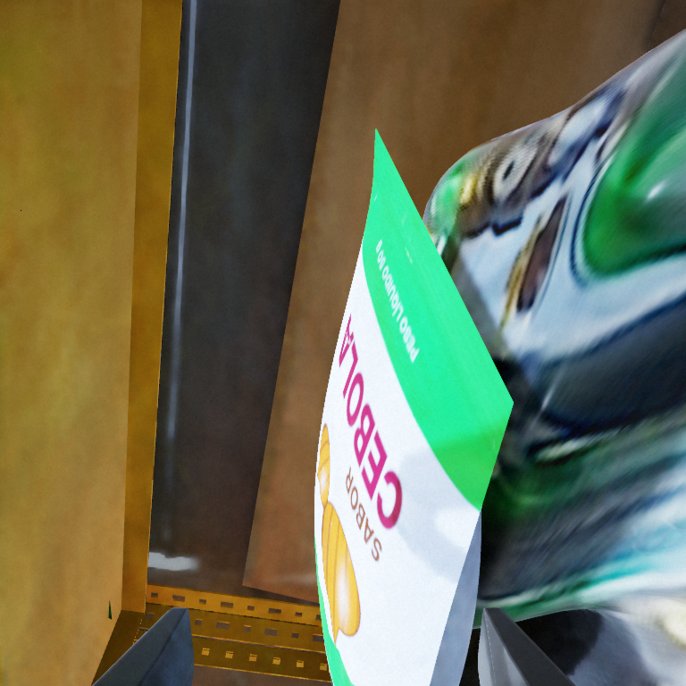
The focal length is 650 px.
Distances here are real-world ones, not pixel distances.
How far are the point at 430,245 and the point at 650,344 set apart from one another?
0.048 metres

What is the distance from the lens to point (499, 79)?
1.372 ft

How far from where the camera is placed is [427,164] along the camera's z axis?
1.477 ft

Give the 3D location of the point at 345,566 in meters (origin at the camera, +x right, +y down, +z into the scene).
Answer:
(0.001, 0.055, 0.157)

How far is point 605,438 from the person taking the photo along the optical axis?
0.141 metres

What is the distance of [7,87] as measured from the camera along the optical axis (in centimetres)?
25.5

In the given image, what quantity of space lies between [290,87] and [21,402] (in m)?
0.278

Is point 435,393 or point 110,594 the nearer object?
point 435,393

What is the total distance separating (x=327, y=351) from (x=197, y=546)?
30.5cm

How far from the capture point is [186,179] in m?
0.493

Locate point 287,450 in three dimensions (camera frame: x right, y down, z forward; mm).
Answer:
(-51, 98, 589)

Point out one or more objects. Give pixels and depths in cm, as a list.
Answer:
- snack bag (380, 456): 13.7 cm

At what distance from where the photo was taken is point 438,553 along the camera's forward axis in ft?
0.391

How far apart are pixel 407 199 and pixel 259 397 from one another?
18.27 inches

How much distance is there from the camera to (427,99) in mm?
430

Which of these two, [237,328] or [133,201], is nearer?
[133,201]

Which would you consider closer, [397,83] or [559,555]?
[559,555]

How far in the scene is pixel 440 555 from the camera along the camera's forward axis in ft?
0.389
